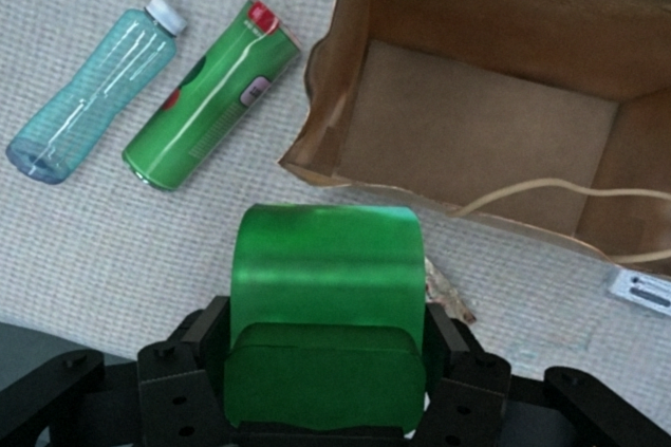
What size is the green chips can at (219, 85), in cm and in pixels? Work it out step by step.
Real size ≈ 20.7 cm
Edges: (137, 176), (279, 20)
Size in pixels = √((279 − 137)² + (176 − 20)²) = 211 px
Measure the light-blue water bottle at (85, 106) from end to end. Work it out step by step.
Real size ≈ 20.9 cm
Edges: (25, 175), (159, 23)
Size in pixels = √((159 − 25)² + (175 − 23)²) = 203 px
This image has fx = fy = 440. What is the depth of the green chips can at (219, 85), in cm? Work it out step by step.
Distance = focal length × real size / size in pixels = 440 × 20.7 / 211 = 43.2 cm
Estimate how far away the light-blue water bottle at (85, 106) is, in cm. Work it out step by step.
Distance = focal length × real size / size in pixels = 440 × 20.9 / 203 = 45.3 cm
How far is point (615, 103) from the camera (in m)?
0.461
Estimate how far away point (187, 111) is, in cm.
42.4
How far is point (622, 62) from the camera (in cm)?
37.3
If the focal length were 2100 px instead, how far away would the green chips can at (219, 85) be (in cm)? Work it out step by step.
Distance = focal length × real size / size in pixels = 2100 × 20.7 / 211 = 206.0 cm
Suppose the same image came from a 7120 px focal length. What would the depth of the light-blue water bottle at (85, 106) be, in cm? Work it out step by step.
Distance = focal length × real size / size in pixels = 7120 × 20.9 / 203 = 733.0 cm
